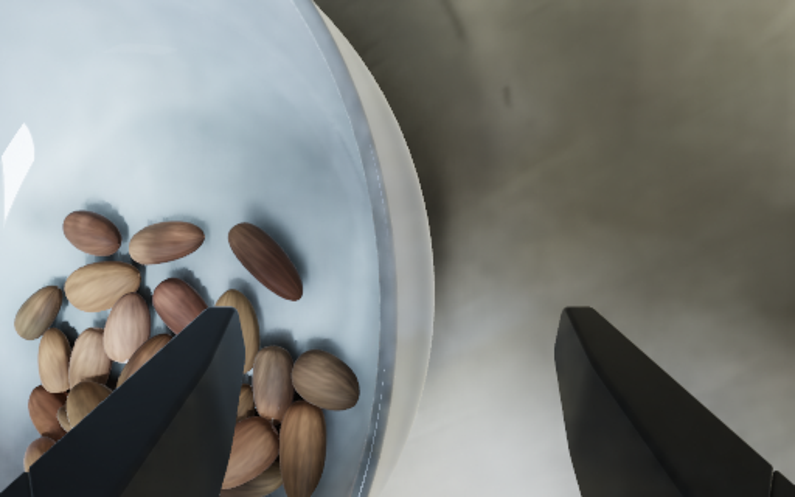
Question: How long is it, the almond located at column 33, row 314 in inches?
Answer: about 0.8 inches

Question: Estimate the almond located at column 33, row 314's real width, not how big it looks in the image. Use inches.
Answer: about 0.4 inches

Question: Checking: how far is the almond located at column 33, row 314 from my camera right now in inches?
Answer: about 7.4 inches

